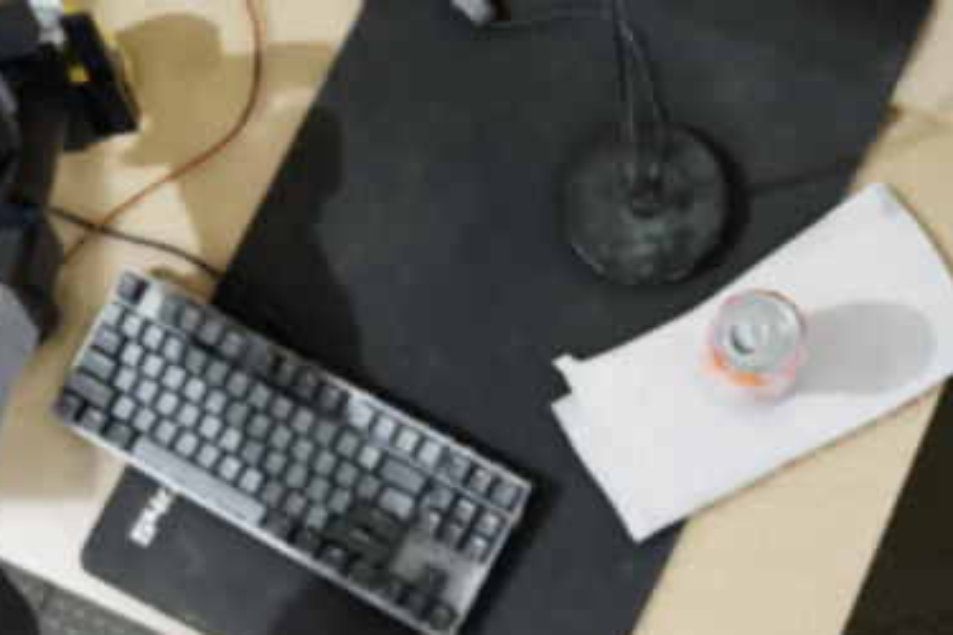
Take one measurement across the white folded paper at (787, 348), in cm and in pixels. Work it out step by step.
Actual size ≈ 29.7 cm
Edges: (584, 463), (942, 261)
Size in the image = sqrt((942 - 584)^2 + (463 - 261)^2) = 411 px
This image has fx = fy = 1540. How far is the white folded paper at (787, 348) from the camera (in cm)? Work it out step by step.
Distance = focal length * actual size / size in the image = 1540 * 29.7 / 411 = 111.3 cm
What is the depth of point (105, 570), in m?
1.164
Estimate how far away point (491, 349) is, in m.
1.153
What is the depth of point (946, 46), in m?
1.127
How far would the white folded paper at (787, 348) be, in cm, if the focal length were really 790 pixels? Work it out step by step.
Distance = focal length * actual size / size in the image = 790 * 29.7 / 411 = 57.1 cm
